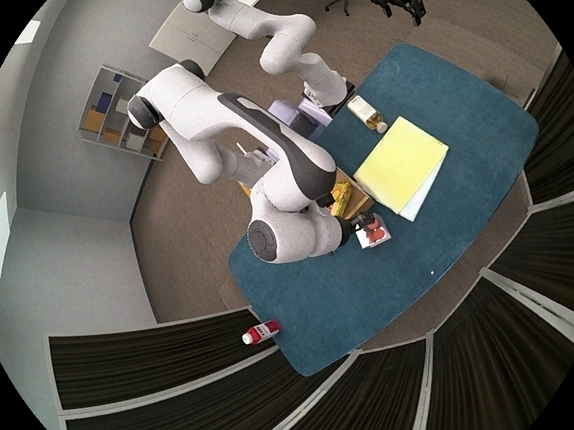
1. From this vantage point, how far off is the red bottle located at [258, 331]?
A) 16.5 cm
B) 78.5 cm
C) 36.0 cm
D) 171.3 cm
B) 78.5 cm
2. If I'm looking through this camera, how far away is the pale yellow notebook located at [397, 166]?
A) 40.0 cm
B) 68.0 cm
B) 68.0 cm
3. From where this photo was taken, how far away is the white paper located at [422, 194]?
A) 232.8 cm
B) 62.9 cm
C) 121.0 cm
B) 62.9 cm
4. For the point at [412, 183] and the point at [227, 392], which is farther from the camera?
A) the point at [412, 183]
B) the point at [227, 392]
B) the point at [227, 392]
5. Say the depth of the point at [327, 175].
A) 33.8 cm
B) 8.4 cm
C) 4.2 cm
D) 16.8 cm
A) 33.8 cm
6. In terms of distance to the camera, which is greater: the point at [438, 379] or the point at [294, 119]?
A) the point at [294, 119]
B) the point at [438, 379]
A) the point at [294, 119]
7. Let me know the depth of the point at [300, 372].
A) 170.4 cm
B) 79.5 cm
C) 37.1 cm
B) 79.5 cm
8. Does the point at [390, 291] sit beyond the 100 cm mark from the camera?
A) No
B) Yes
A) No
